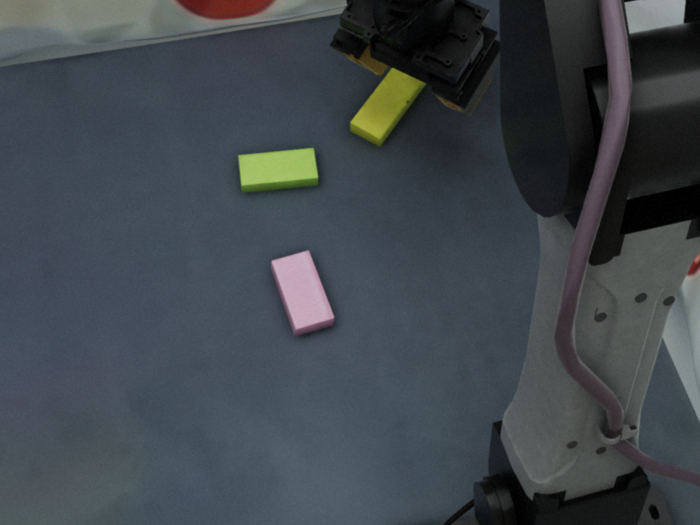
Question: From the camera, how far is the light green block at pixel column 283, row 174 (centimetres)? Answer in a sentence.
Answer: The light green block at pixel column 283, row 174 is at a depth of 78.6cm.

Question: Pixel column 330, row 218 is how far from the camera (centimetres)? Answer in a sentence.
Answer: Looking through the camera, pixel column 330, row 218 is about 78.2cm away.

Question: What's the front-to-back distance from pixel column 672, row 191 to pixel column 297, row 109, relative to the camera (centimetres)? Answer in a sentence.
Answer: The distance from the camera to pixel column 297, row 109 minus the distance to pixel column 672, row 191 comes out to 43.9cm.

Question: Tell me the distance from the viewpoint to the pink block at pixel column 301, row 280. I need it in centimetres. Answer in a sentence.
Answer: From where the picture was taken, the pink block at pixel column 301, row 280 is about 73.9cm away.

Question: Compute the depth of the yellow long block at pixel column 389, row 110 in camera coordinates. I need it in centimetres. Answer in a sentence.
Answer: The distance between the lens and the yellow long block at pixel column 389, row 110 is 82.3cm.

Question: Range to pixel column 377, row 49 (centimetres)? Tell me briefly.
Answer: The depth of pixel column 377, row 49 is 69.3cm.

